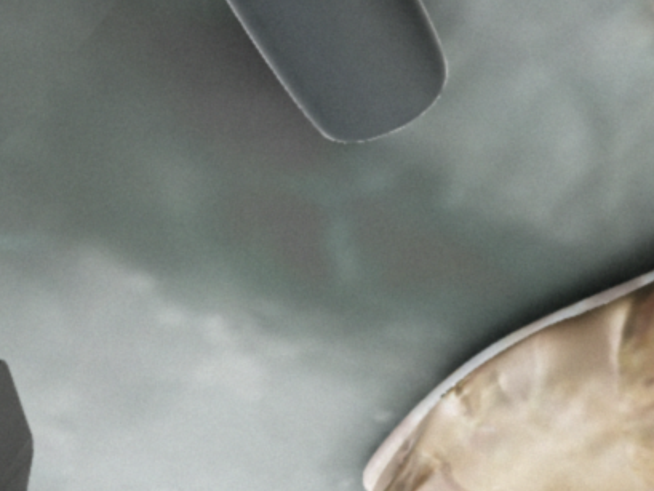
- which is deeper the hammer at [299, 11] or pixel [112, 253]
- Pixel [112, 253]
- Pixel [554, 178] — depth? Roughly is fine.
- 26 cm
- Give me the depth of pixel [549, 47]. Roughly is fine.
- 24 cm
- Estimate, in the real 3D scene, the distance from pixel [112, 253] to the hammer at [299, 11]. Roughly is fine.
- 11 cm
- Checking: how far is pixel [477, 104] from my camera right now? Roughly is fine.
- 25 cm
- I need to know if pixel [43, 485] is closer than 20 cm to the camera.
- No
